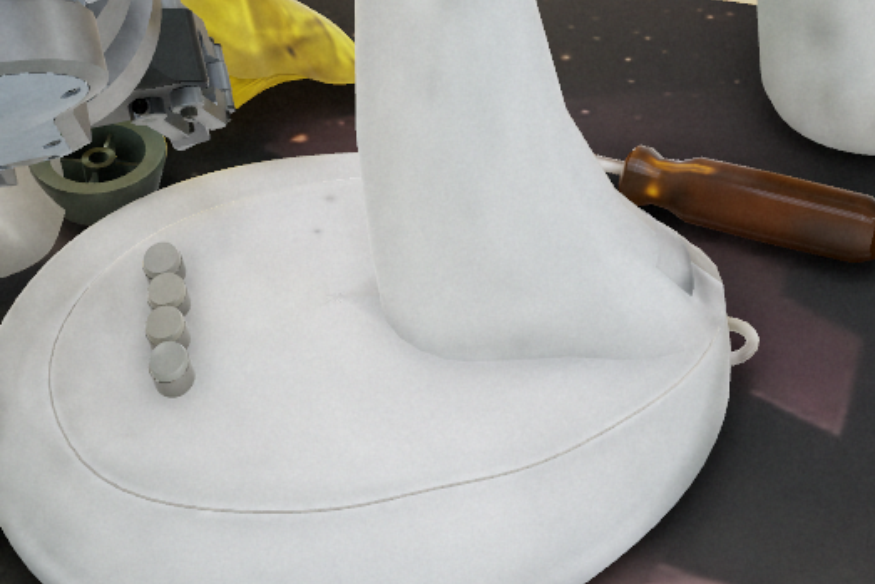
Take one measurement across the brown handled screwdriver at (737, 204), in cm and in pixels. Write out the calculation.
Physical size ≈ 2.4 cm
Opposite edges: (730, 234), (746, 167)
Size in pixels = √((746 − 730)² + (234 − 167)²) = 69 px
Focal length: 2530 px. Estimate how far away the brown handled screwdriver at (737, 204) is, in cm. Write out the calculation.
Depth = focal length × physical size ÷ size in pixels = 2530 × 2.4 ÷ 69 = 88.0 cm
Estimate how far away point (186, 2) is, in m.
0.90
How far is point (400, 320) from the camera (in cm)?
79.6
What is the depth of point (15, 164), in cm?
64.5
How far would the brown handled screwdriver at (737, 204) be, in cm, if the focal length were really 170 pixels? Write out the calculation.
Depth = focal length × physical size ÷ size in pixels = 170 × 2.4 ÷ 69 = 5.9 cm
